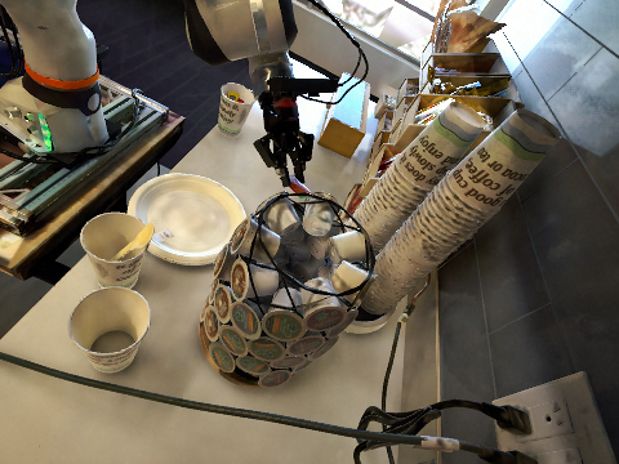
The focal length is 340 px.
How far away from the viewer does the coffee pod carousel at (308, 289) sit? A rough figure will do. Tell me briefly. 35 centimetres.
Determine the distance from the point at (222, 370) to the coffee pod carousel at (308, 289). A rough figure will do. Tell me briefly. Close to 24 centimetres.
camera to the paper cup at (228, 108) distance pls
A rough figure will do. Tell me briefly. 81 centimetres from the camera.
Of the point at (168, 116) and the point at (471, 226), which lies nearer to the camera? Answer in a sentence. The closer one is the point at (471, 226).
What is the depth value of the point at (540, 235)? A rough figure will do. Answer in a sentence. I'd estimate 51 centimetres.
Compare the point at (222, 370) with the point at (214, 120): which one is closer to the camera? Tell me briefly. the point at (222, 370)
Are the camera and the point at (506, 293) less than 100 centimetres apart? Yep
